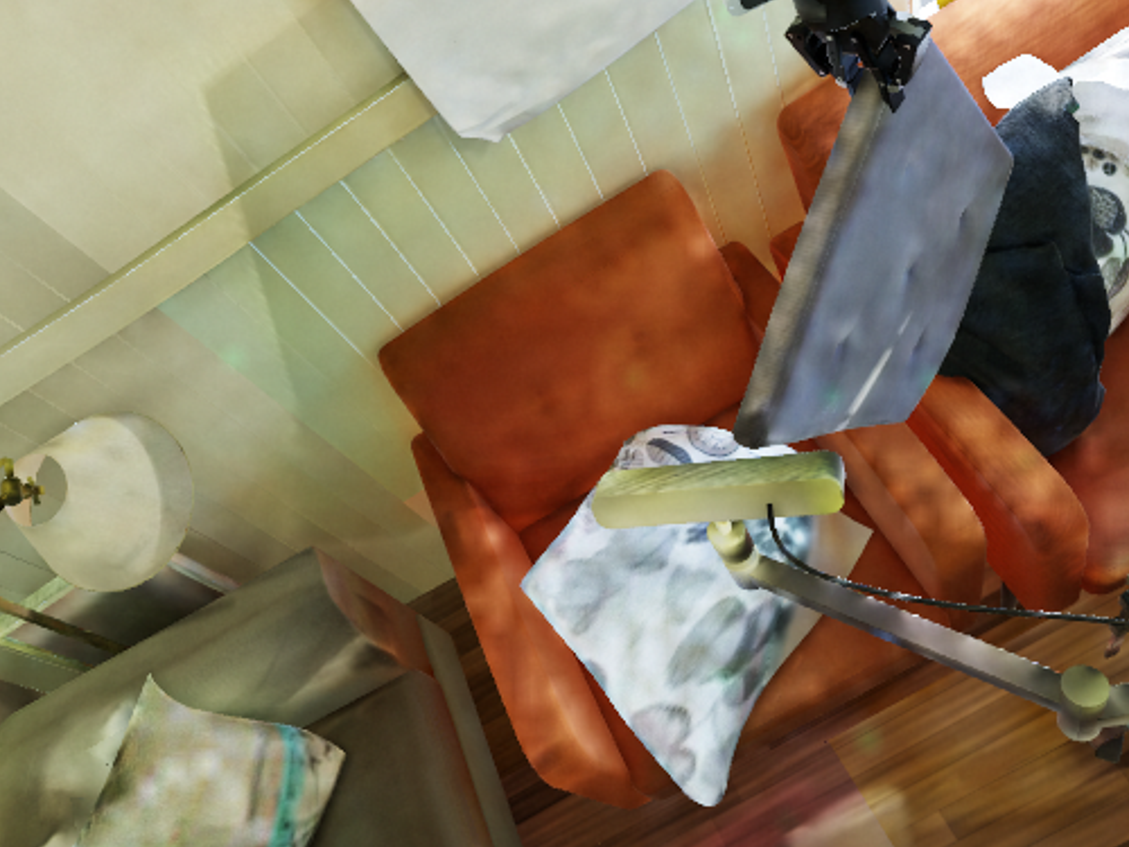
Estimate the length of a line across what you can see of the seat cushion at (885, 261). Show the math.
Real size ≈ 39.2 cm
Edges: (825, 433), (952, 70)
Size in the image = √((952 - 825)² + (433 - 70)²) = 385 px
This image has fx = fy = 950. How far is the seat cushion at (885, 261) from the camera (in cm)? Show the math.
Depth = focal length · real size / size in the image = 950 · 39.2 / 385 = 96.7 cm
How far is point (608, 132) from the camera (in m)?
1.49
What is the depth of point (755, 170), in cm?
167.9
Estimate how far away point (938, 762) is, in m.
1.77
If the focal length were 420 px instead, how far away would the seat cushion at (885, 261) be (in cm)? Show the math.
Depth = focal length · real size / size in the image = 420 · 39.2 / 385 = 42.8 cm
